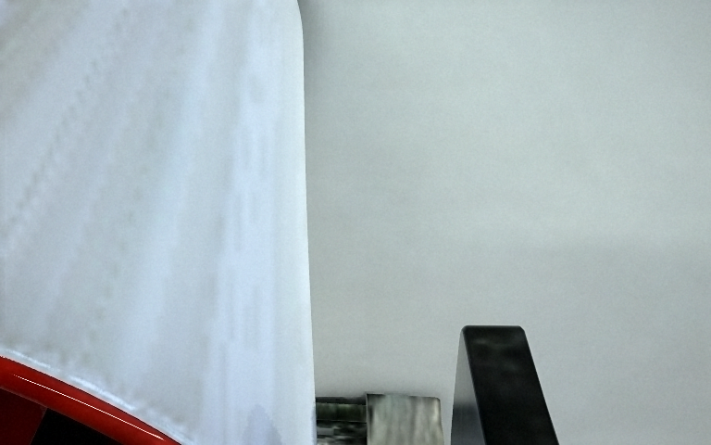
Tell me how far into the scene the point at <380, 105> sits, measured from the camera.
about 0.165 m

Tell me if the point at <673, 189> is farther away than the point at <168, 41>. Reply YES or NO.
YES

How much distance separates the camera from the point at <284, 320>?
about 0.075 m

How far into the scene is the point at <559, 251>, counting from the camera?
about 0.194 m

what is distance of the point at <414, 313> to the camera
about 0.209 m

